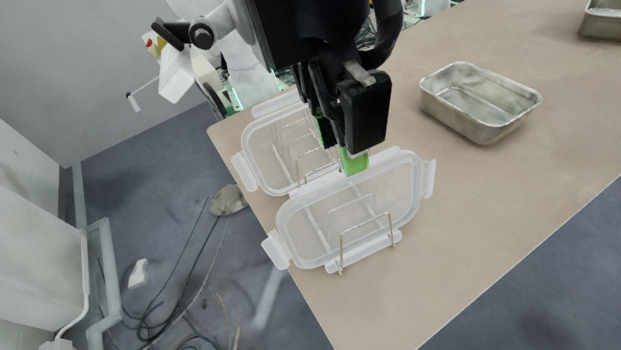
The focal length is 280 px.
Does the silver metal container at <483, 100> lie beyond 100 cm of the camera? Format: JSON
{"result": false}

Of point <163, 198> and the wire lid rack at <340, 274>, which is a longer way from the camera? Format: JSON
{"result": "point <163, 198>"}

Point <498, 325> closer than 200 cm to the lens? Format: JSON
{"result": true}

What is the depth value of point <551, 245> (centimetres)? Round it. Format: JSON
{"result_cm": 122}

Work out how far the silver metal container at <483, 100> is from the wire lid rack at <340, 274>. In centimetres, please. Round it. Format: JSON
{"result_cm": 46}

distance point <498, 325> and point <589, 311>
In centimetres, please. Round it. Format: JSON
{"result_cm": 34}

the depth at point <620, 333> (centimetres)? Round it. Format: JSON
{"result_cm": 99}

